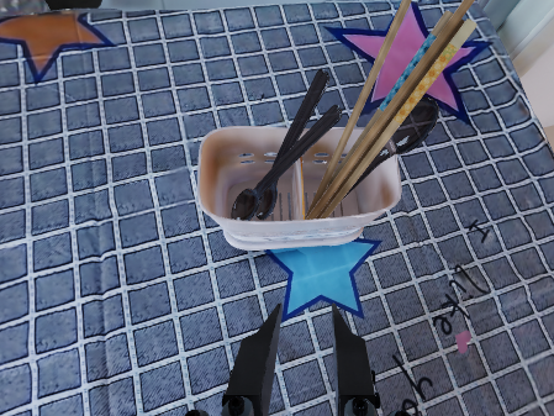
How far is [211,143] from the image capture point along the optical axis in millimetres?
275

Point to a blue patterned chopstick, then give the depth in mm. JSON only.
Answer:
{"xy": [420, 56], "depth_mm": 220}

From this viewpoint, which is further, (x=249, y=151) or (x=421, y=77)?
(x=249, y=151)

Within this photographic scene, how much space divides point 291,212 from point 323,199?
6.8cm

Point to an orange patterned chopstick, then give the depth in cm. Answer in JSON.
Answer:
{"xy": [425, 82], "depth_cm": 21.7}

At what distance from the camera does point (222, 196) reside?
339 millimetres

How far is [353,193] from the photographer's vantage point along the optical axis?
370 millimetres

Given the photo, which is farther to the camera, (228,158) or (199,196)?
(228,158)

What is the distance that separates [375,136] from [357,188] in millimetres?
105

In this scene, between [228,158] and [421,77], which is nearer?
[421,77]

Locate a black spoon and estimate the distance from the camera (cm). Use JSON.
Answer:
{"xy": [251, 198], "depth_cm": 34.1}

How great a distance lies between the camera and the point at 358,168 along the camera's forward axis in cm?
28.1

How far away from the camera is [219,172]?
31.6cm

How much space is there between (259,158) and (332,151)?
0.242ft

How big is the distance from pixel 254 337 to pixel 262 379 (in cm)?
2.2

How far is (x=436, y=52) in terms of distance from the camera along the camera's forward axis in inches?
8.28

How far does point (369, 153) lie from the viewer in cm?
26.8

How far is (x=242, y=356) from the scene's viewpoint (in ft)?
0.425

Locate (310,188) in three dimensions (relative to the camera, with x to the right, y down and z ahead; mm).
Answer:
(39, -24, 371)

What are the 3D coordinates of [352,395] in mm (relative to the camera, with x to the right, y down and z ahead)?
(26, 64, 109)
